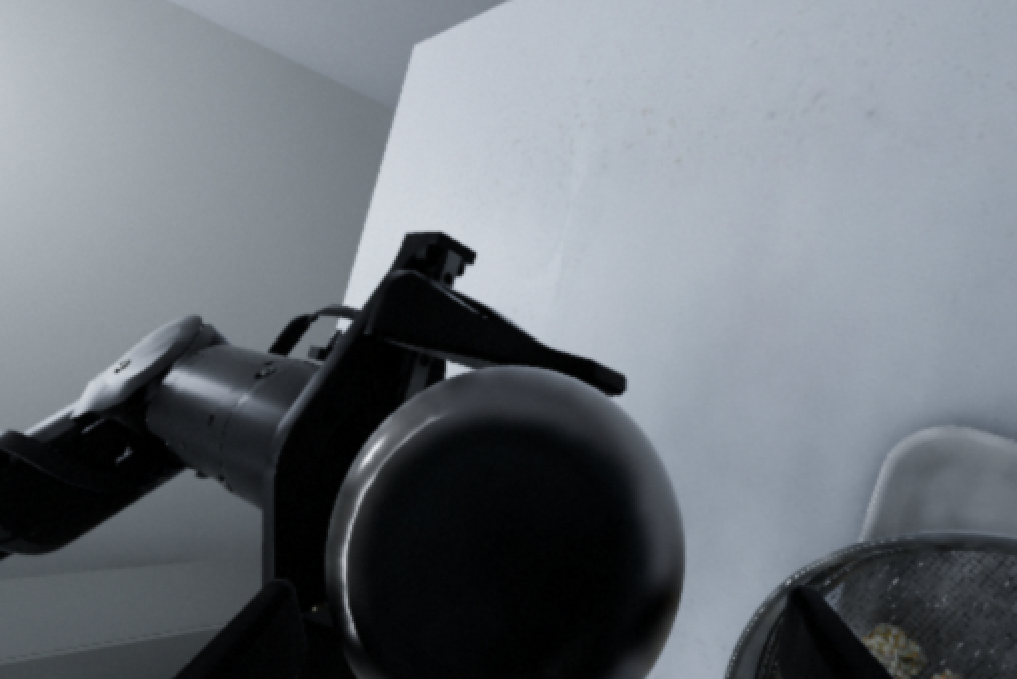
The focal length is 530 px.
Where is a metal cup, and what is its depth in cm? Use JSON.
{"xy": [461, 557], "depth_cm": 9.4}
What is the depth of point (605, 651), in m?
0.089
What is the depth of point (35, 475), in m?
0.237
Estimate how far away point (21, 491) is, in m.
0.236
